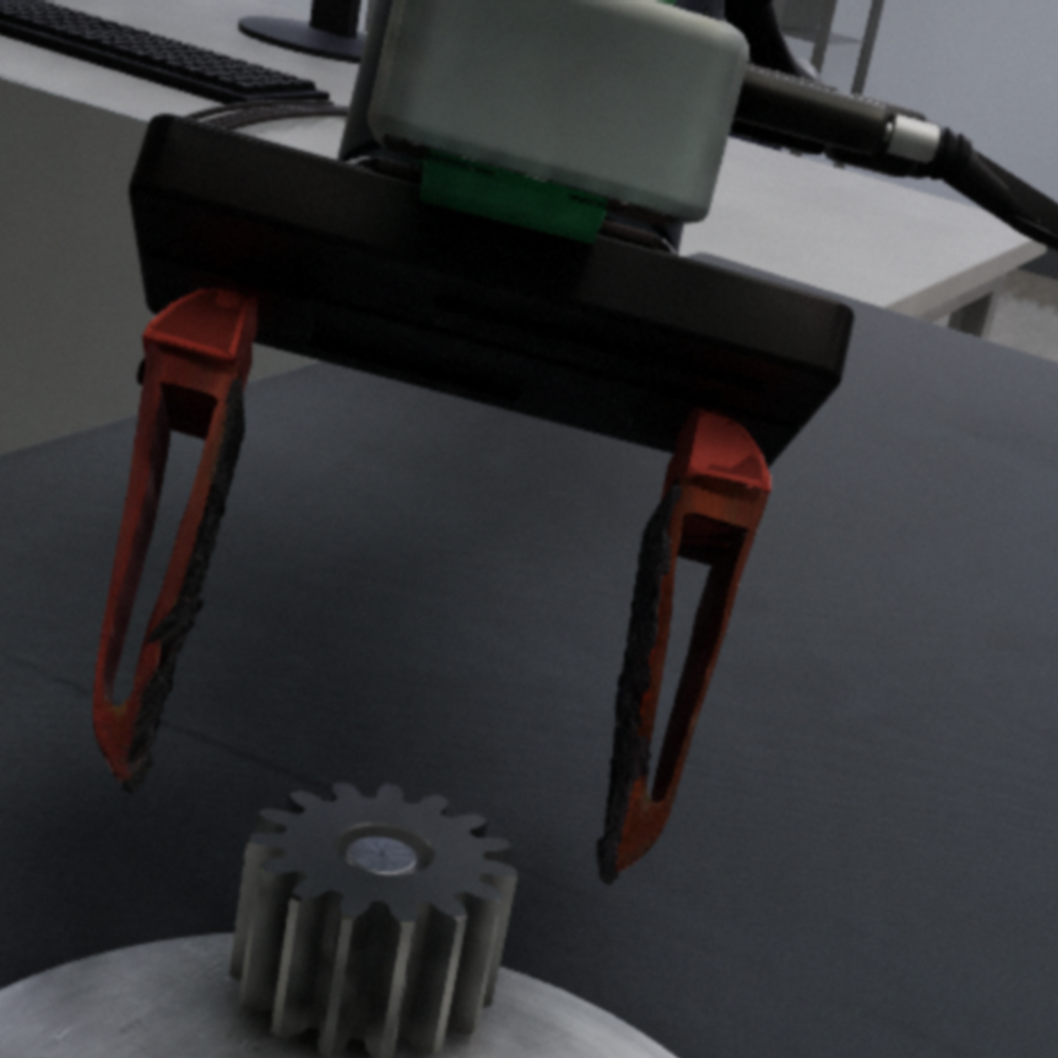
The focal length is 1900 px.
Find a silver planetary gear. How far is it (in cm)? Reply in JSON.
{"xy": [339, 916], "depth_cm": 28.2}
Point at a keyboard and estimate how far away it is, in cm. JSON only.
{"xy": [42, 32], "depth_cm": 175.9}
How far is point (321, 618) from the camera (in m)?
0.452
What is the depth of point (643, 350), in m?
0.292
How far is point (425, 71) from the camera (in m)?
0.221
